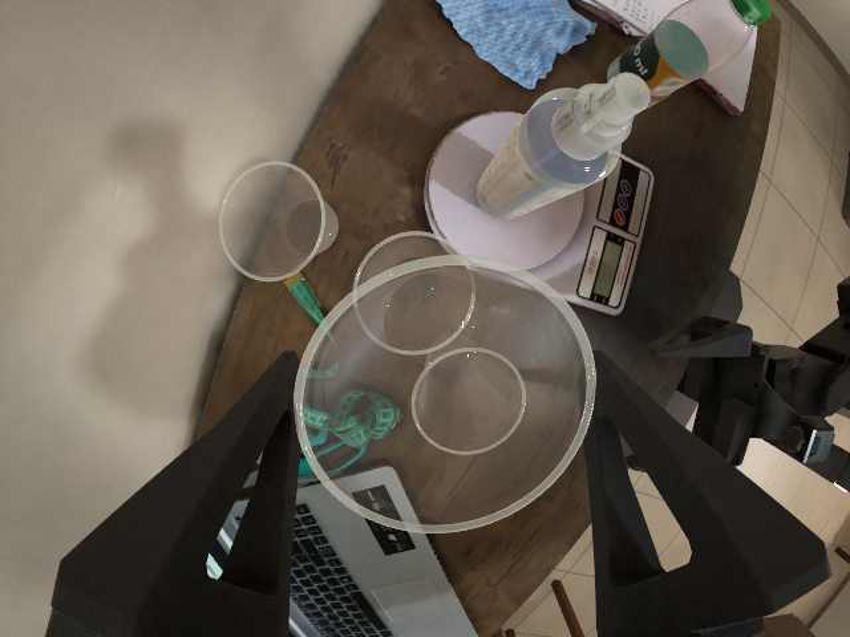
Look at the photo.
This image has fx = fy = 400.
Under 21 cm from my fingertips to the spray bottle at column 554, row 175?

Yes

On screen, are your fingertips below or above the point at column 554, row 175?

Below

